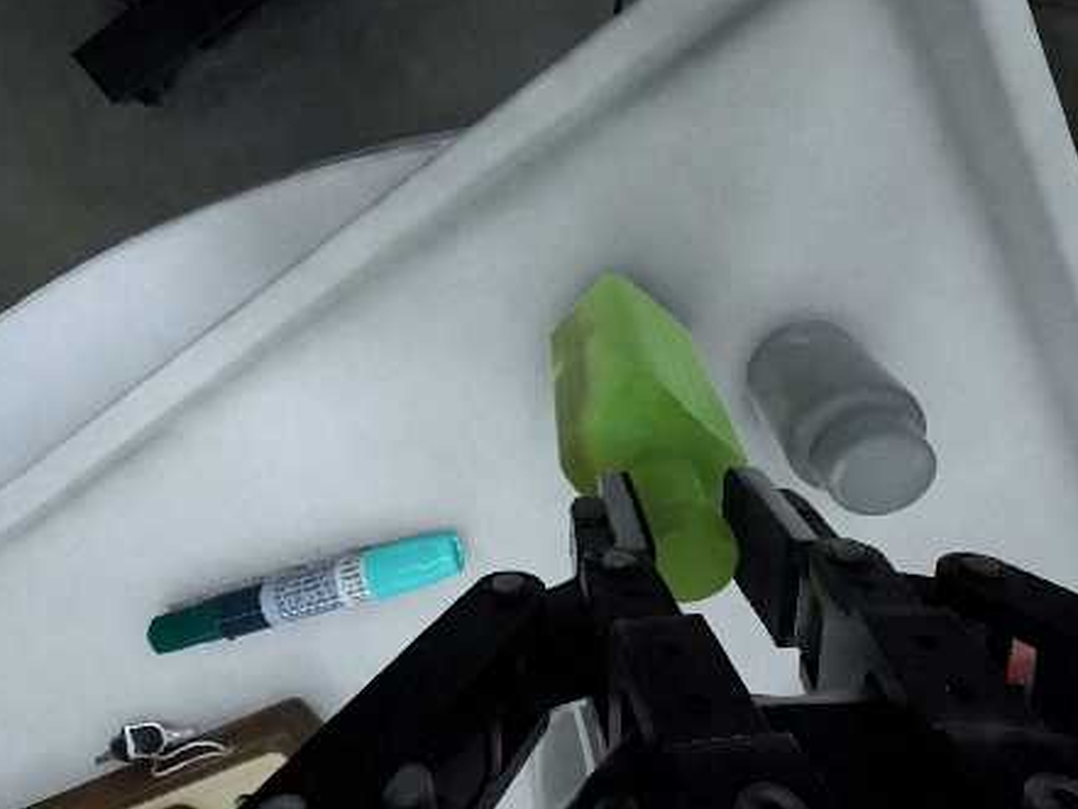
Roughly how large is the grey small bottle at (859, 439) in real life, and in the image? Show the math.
Actual size ≈ 7.6 cm
Opposite edges: (762, 342), (919, 498)
Size in pixels = sqrt((919 - 762)^2 + (498 - 342)^2) = 221 px
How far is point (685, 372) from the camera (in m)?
0.206
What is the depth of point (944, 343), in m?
0.272
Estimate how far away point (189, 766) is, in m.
0.340
